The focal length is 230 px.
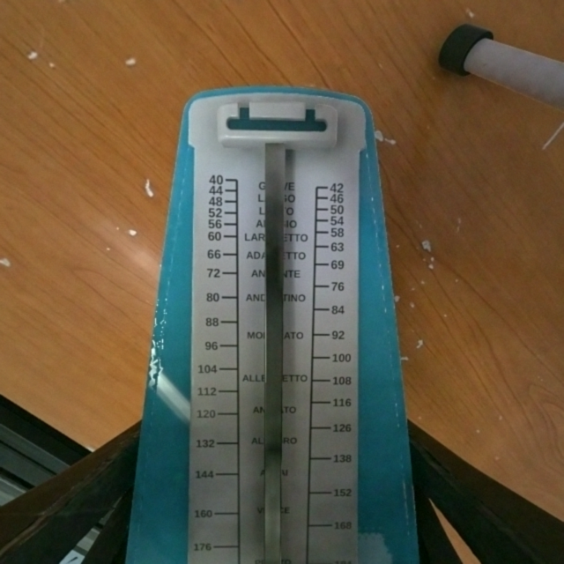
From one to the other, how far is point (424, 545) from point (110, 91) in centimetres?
24.4

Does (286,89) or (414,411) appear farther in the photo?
(414,411)

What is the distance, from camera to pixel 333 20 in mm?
132

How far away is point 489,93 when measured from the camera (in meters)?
0.14

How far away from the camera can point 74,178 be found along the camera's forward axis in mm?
147

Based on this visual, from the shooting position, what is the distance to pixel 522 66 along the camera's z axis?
0.343 ft

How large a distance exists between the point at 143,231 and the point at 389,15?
199mm

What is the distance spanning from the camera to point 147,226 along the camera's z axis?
0.15m

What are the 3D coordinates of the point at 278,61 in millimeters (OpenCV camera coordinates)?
(-2, -131, 135)

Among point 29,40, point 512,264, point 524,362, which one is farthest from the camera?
point 524,362

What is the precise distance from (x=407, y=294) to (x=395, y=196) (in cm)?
7.4

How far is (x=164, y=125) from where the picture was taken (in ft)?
0.46

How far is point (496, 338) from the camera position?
0.19m

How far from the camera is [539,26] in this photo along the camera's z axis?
0.14 m

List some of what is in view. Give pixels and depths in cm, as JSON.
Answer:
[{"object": "blue metronome", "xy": [241, 333], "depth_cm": 4.8}, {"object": "white music stand", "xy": [472, 49], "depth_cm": 11.9}]

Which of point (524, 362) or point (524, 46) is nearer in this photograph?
point (524, 46)

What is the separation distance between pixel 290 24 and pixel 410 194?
124 mm

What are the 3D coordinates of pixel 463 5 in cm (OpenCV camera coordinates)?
(10.5, -16.0, 13.2)
